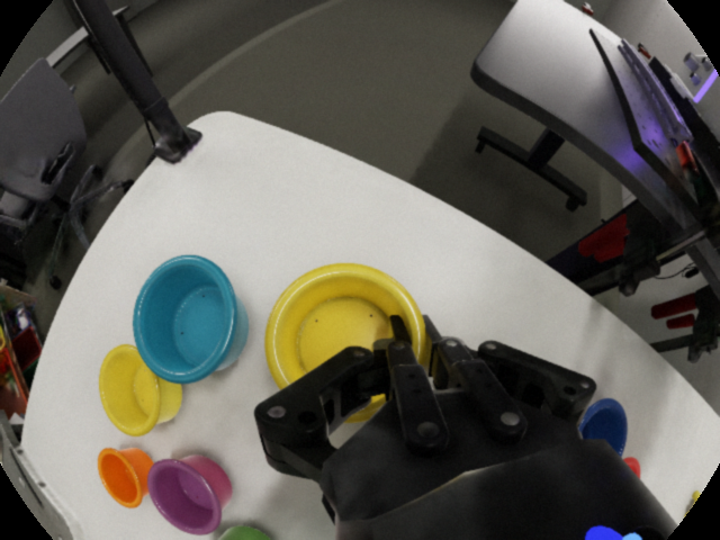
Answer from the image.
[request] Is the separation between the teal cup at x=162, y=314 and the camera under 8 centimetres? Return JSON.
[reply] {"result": false}
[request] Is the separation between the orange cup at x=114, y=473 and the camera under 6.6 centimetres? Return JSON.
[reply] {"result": false}
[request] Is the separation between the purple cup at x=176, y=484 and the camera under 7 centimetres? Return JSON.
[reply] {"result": false}
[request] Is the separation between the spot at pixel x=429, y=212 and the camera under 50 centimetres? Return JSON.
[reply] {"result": true}
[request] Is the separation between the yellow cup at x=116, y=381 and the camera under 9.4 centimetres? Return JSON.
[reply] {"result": false}
